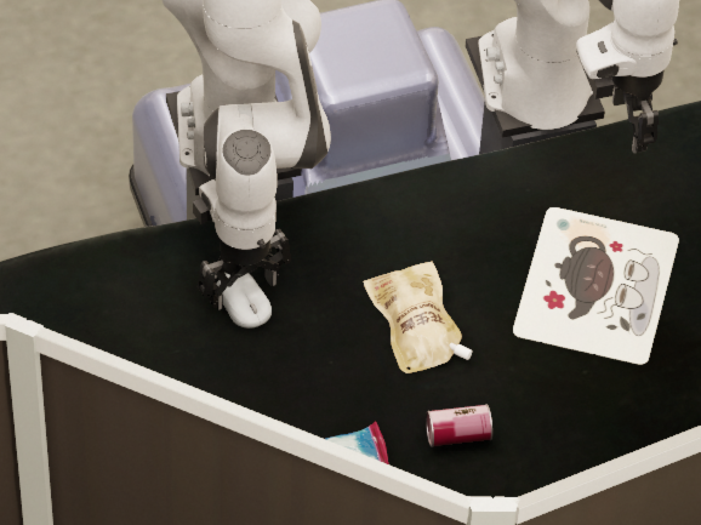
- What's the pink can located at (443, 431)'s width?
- 0.05 meters.
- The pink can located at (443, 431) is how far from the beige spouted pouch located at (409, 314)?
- 0.23 meters.
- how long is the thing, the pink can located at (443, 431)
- 0.10 meters.
